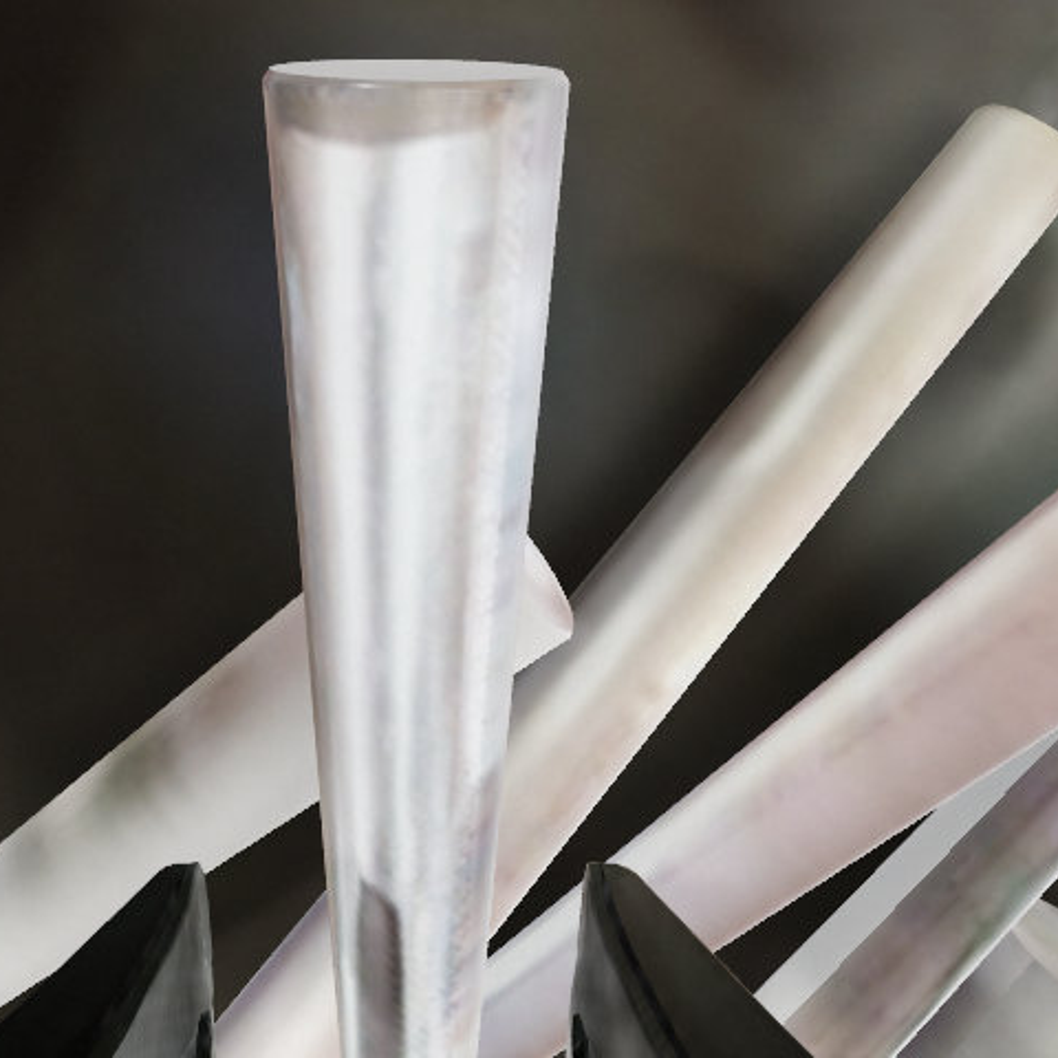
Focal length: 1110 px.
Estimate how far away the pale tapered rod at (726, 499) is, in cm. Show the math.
Physical size ~ 1.6 cm
Endpoints: (681, 464), (793, 551)
Size in pixels = sqrt((793 - 681)**2 + (551 - 464)**2) = 142 px
Depth = focal length * physical size / size in pixels = 1110 * 1.6 / 142 = 12.5 cm
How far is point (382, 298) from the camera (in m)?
0.082
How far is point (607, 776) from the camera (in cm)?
13.4
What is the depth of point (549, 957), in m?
0.150
